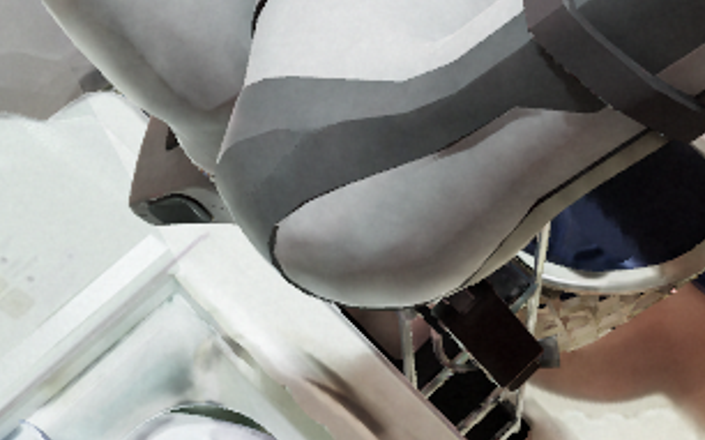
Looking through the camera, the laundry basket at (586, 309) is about 1.42 meters away.
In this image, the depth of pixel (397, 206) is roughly 0.39 meters.
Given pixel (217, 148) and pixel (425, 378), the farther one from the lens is pixel (425, 378).
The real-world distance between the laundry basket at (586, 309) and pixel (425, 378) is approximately 0.23 meters.
